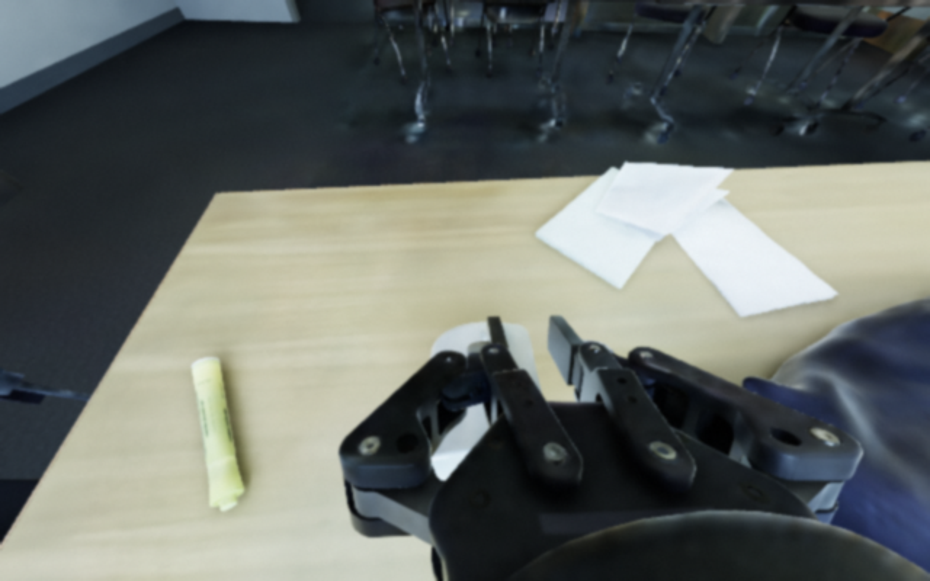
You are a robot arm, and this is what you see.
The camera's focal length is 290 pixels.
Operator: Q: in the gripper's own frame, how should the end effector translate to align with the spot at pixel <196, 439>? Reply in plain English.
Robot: For a straight-on approach to the spot at pixel <196, 439>, shift the end effector 0.248 meters left and 0.109 meters down.
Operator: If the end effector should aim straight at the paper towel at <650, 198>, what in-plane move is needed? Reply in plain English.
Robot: Before approaching the paper towel at <650, 198>, the arm must first move 0.199 meters right and 0.076 meters up.
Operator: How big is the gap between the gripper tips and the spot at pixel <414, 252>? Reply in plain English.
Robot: Right now, the spot at pixel <414, 252> is 0.213 meters from the gripper tips.
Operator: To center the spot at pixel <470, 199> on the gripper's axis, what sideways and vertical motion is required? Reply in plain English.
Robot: Aligning the claw with the spot at pixel <470, 199> in the gripper's own frame takes 0.026 meters left and 0.074 meters up.
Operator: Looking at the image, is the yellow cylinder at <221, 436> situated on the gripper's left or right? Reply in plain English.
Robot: In this image, the yellow cylinder at <221, 436> sits on the gripper's left.
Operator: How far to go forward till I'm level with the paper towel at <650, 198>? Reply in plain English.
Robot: The remaining forward travel before the fingers are even with the paper towel at <650, 198> is 0.226 meters.
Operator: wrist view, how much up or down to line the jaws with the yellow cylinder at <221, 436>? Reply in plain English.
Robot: In gripper coordinates, the vertical delta from the gripper's pointing axis to the yellow cylinder at <221, 436> is 0.098 meters down.
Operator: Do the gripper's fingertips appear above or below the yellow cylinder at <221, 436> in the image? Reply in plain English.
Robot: The gripper's fingertips appear above the yellow cylinder at <221, 436> in the image.
